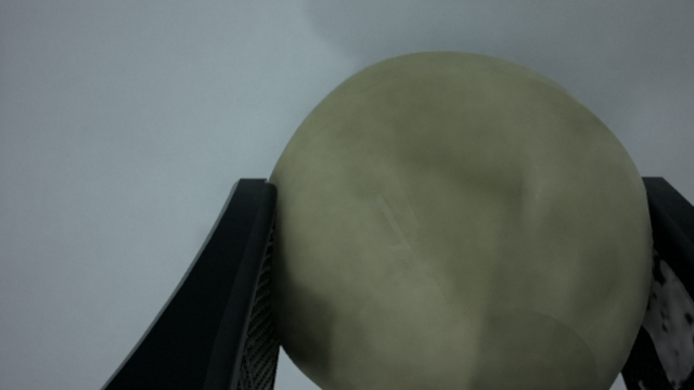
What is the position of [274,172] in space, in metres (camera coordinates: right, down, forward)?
(-0.011, -0.003, 0.096)

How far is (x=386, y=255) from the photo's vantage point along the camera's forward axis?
7.4 centimetres

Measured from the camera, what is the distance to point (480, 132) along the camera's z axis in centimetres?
7.6

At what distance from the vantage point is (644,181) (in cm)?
9.3

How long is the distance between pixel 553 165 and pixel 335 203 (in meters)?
0.03

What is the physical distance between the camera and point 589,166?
0.08 meters

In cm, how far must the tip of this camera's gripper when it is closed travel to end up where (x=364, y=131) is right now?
2.6

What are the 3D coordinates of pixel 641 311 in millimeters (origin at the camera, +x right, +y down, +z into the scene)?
(38, 15, 81)

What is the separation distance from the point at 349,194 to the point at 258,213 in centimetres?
1.4

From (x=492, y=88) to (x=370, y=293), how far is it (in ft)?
0.10

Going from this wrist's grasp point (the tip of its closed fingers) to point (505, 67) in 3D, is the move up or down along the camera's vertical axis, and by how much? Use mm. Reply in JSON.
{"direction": "up", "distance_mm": 21}

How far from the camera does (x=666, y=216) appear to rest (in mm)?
85

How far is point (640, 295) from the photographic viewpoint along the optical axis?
79mm

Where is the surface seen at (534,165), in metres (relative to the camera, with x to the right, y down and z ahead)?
(0.023, -0.004, 0.075)

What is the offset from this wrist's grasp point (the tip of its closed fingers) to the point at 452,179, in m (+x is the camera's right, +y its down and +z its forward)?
(-0.003, -0.006, -0.027)

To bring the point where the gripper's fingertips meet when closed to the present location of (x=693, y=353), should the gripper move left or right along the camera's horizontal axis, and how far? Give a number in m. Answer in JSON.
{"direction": "right", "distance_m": 0.027}

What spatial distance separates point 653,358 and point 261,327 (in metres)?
0.06

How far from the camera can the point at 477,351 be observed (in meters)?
0.07

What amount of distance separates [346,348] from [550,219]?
0.03m

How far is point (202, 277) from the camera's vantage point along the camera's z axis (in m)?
0.07

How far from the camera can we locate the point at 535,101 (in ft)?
0.27

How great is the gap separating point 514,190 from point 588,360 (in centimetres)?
2.1

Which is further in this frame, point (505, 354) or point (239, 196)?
point (239, 196)
